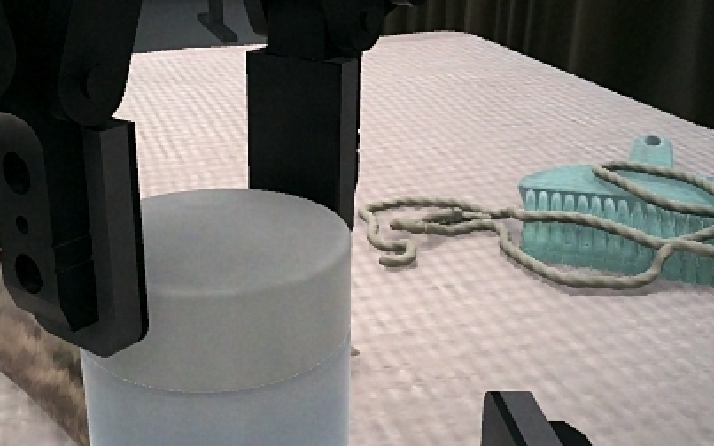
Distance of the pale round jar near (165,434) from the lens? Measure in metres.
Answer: 0.160 metres
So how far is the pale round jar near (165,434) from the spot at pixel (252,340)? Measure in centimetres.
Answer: 2.3 centimetres
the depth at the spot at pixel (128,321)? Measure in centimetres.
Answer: 14.7 centimetres
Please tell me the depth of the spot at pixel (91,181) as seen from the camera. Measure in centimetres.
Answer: 13.8 centimetres
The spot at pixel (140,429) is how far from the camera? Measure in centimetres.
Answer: 16.1 centimetres
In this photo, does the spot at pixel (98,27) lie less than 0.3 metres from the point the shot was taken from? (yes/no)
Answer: Yes
